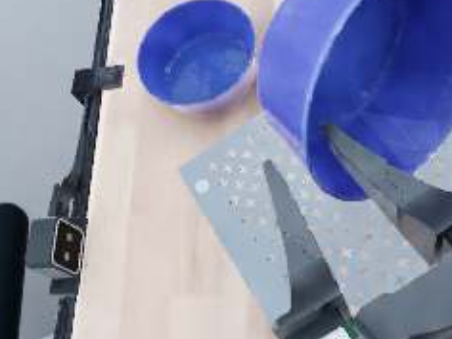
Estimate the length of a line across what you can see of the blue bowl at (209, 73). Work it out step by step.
Physical size ≈ 11.6 cm
Edges: (136, 57), (254, 57)
Size in the image = 254 − 136 = 118 px
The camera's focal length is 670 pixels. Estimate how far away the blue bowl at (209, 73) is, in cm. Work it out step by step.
Distance from the camera = focal length × physical size ÷ size in the image = 670 × 11.6 ÷ 118 = 65.9 cm
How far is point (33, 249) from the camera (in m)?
0.591
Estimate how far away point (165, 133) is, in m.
0.659
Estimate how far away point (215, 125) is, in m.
0.643
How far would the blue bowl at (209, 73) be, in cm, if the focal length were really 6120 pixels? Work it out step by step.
Distance from the camera = focal length × physical size ÷ size in the image = 6120 × 11.6 ÷ 118 = 601.6 cm
